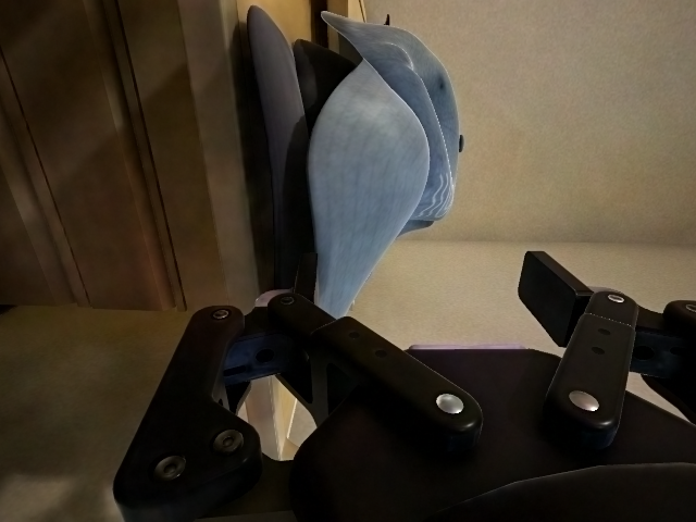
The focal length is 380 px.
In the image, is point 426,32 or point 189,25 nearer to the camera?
point 189,25

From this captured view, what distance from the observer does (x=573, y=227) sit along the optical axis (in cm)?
98.5

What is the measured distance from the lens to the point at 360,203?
15.4 cm

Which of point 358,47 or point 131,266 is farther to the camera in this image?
point 131,266

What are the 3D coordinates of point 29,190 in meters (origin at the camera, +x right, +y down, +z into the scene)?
(-0.381, -0.084, 0.453)

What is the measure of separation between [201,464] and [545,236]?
107.9 centimetres

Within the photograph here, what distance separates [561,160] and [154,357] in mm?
952

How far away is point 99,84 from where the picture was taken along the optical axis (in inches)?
15.20

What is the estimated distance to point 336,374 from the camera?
0.095 metres

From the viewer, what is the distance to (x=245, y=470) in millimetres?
66

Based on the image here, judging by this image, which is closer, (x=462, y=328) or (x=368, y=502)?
(x=368, y=502)

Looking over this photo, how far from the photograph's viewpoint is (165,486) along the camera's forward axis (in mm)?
61

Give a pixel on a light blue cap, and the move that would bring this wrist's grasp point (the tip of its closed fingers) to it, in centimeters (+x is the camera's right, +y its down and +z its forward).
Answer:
(402, 179), offset (-0.6, -3.4, -0.5)

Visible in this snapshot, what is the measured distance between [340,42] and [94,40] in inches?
9.56

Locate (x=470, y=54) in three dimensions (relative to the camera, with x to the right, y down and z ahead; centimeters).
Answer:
(26.9, -45.4, 85.0)

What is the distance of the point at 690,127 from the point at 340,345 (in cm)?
115.4

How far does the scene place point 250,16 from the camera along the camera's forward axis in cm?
15.2

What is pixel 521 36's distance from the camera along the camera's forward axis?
83.1cm
